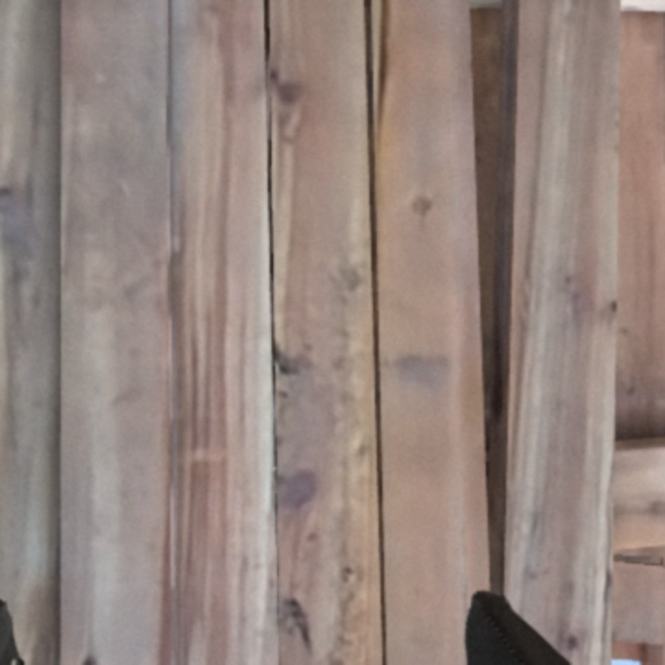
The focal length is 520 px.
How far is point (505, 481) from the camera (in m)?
0.272
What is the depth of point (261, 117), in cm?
28.1
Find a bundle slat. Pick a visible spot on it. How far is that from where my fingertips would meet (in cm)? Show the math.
Where the fingertips would meet: pixel (243, 619), depth ≈ 9.4 cm
Bundle slat: pixel (102, 143), depth ≈ 27.1 cm
Forward = object depth - fingertip depth = 27.1 - 9.4 = 17.7 cm
Right of the fingertips ≈ -8.2 cm
Down from the fingertips ≈ -14.9 cm
Distance = √(forward² + right² + down²) = √(17.7² + (-8.2)² + (-14.9)²) = 24.5 cm
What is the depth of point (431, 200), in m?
0.279
